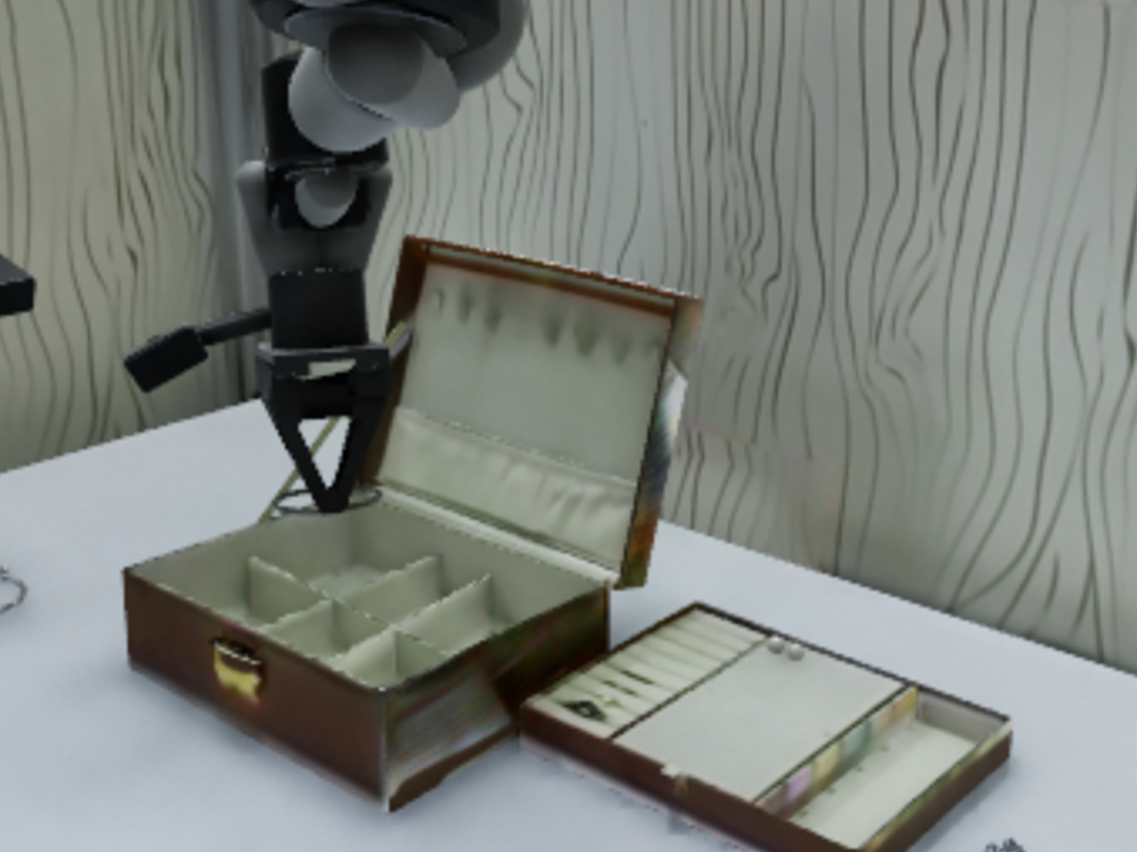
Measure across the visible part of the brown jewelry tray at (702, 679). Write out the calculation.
Actual size: about 22.1 cm
Edges: (571, 674), (945, 813)
Apparent size = sqrt((945 - 571)^2 + (813 - 674)^2) = 399 px
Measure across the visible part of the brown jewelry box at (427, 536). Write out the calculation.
Actual size: about 33.7 cm
Edges: (255, 740), (643, 282)
Apparent size = sqrt((643 - 255)^2 + (740 - 282)^2) = 600 px
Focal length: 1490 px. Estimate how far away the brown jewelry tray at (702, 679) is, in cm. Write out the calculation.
Distance from the camera = focal length * actual size / apparent size = 1490 * 22.1 / 399 = 82.5 cm
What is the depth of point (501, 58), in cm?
60.0
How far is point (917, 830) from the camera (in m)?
0.731
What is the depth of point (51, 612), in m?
0.938
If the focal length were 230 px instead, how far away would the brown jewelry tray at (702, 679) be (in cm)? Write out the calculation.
Distance from the camera = focal length * actual size / apparent size = 230 * 22.1 / 399 = 12.7 cm
